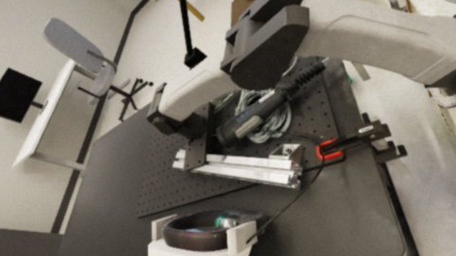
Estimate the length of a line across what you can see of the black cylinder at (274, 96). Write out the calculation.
Actual size ≈ 24.6 cm
Edge pixels: (219, 141), (319, 61)
Size in pixels = √((319 − 219)² + (141 − 61)²) = 128 px
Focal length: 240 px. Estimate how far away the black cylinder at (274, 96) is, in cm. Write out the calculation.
Depth = focal length × actual size ÷ size in pixels = 240 × 24.6 ÷ 128 = 46.1 cm
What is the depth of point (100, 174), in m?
1.032
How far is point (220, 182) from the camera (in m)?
0.532
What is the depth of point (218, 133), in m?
0.510
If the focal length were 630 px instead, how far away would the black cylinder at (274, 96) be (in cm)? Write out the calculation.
Depth = focal length × actual size ÷ size in pixels = 630 × 24.6 ÷ 128 = 121.1 cm
